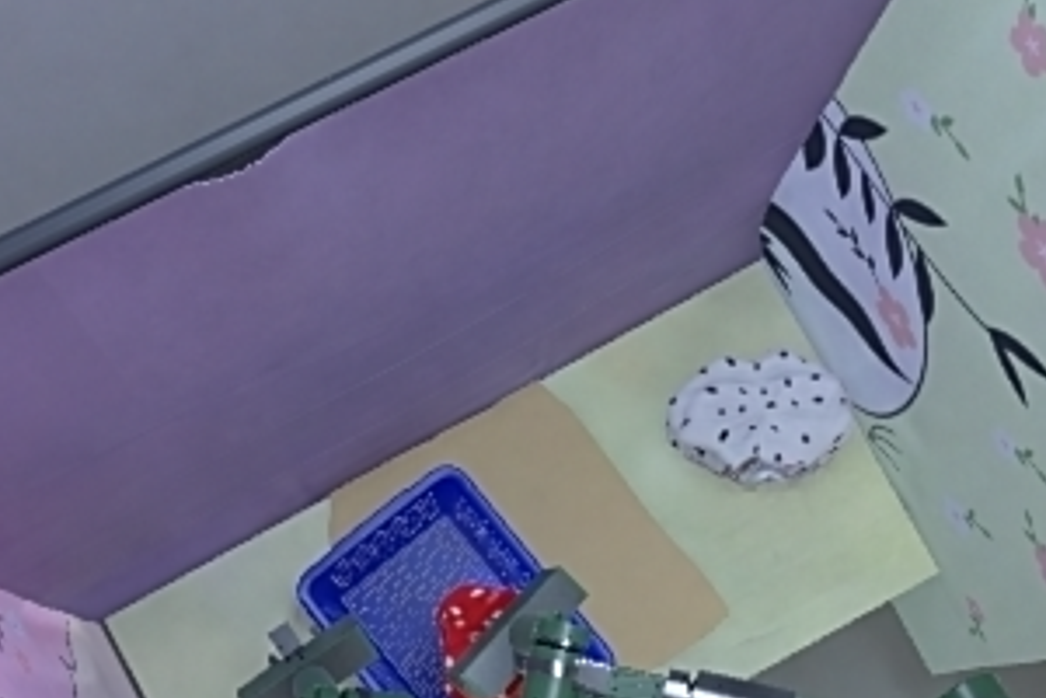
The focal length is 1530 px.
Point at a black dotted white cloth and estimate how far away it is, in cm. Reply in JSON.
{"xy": [761, 399], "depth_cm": 200.6}
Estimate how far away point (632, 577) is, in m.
2.047
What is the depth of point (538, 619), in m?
1.447
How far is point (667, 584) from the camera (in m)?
2.046
